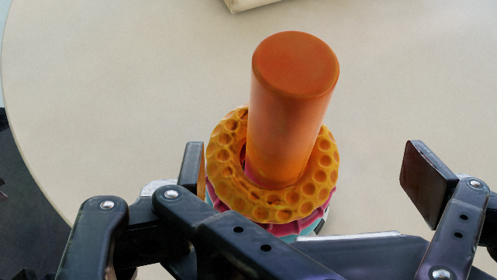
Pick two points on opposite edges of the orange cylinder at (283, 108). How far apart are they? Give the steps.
Real size ≈ 3.8 cm
Edge pixels: (249, 106), (326, 111)
Apparent size = √((326 − 249)² + (111 − 106)²) = 77 px
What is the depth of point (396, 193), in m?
0.341
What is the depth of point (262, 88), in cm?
16.7
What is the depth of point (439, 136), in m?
0.369
